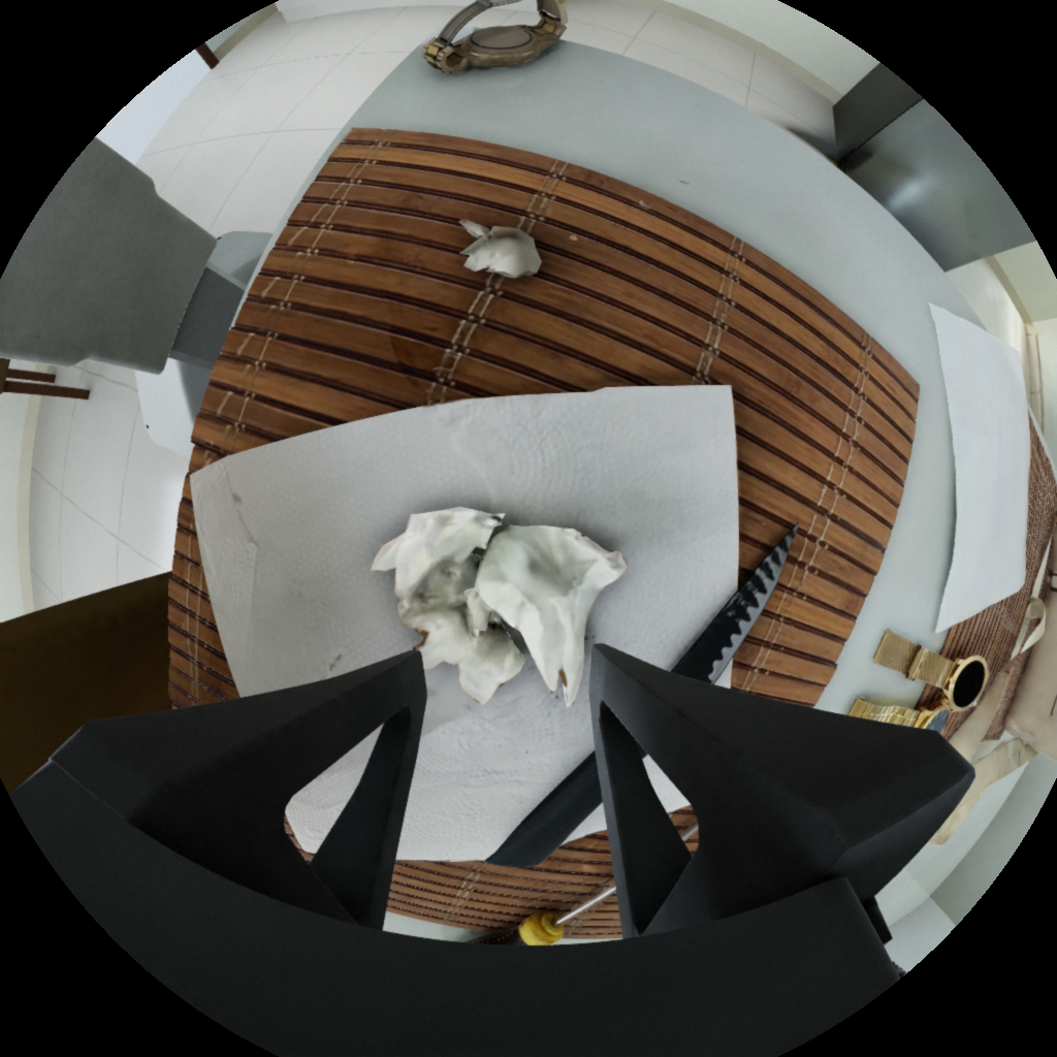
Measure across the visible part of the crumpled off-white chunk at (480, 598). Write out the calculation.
Physical size ~ 7.0 cm
Endpoints: (375, 557), (584, 638)
Size in pixels = sqrt((584 - 375)**2 + (638 - 557)**2) = 224 px
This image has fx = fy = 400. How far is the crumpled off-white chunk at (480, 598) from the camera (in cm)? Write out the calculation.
Depth = focal length * physical size / size in pixels = 400 * 7.0 / 224 = 12.5 cm
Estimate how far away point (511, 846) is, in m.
0.138
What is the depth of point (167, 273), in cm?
22.4
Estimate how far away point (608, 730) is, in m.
0.074
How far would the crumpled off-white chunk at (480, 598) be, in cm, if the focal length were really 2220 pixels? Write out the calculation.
Depth = focal length * physical size / size in pixels = 2220 * 7.0 / 224 = 69.4 cm
